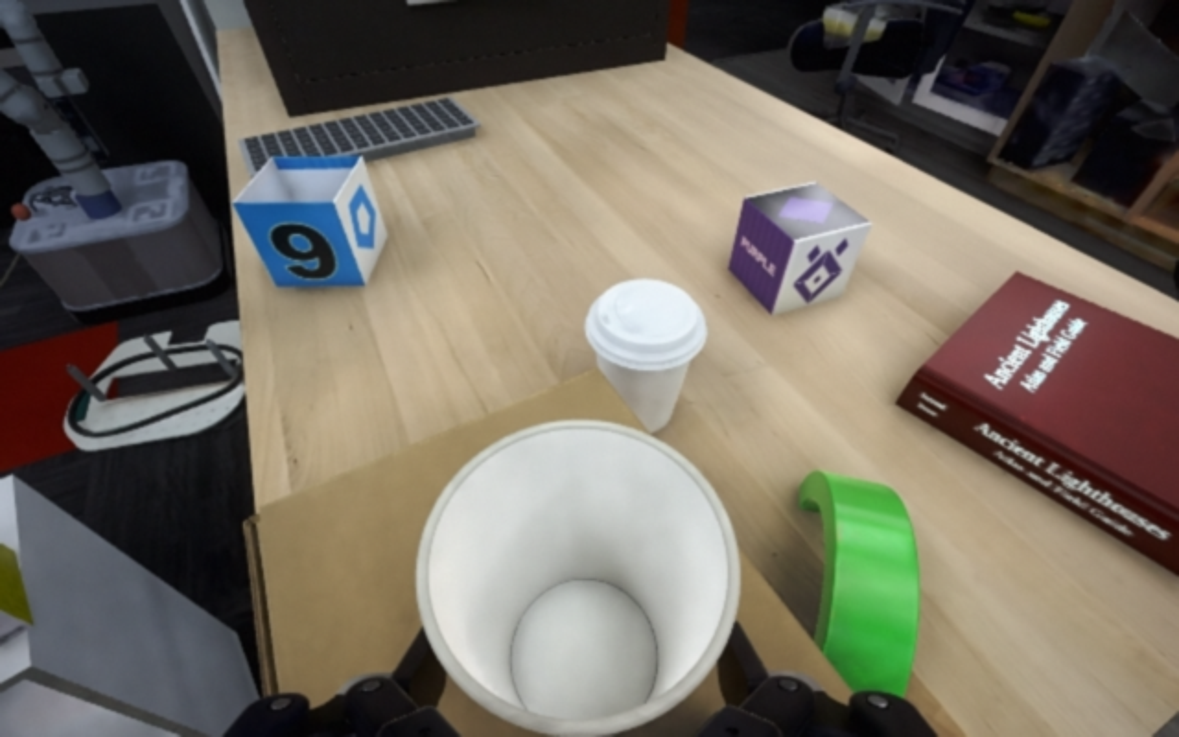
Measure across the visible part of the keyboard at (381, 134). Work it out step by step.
Real size ≈ 30.1 cm
Edge pixels: (245, 162), (473, 116)
Apparent size = √((473 − 245)² + (162 − 116)²) = 233 px
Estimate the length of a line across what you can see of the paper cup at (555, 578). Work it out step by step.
Real size ≈ 8.7 cm
Edge pixels: (416, 578), (740, 578)
Apparent size = 740 − 416 = 324 px
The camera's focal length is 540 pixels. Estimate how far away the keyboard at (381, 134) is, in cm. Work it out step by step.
Distance = focal length × real size ÷ apparent size = 540 × 30.1 ÷ 233 = 69.8 cm
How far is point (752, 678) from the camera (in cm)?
13.8
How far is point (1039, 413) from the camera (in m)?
0.38
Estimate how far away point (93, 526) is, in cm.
131.3
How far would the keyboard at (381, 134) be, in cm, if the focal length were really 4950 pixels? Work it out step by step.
Distance = focal length × real size ÷ apparent size = 4950 × 30.1 ÷ 233 = 639.5 cm
